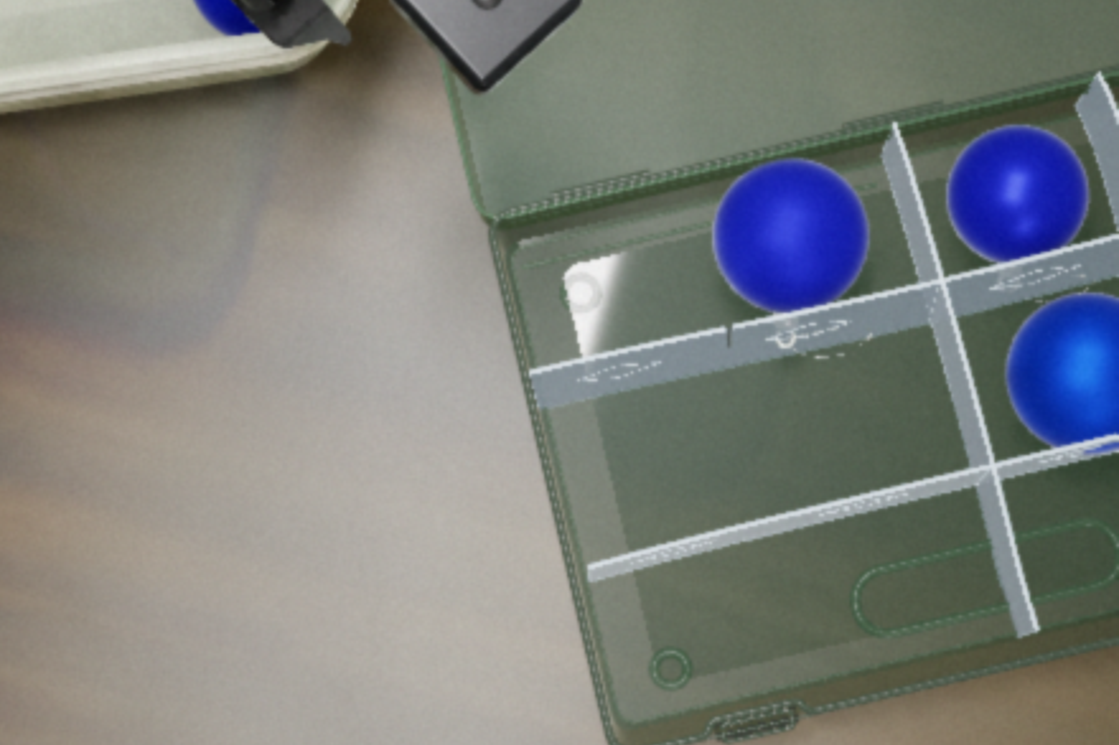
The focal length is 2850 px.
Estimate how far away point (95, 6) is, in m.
1.065
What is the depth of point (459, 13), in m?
0.821
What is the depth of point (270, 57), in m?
0.994
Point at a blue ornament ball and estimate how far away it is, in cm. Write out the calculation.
Position in the image: (812, 242)
Opposite edges: (715, 254), (866, 216)
Span in the image = √((866 − 715)² + (254 − 216)²) = 156 px
Actual span ≈ 5.4 cm
Depth = focal length × actual span / span in the image = 2850 × 5.4 / 156 = 98.7 cm
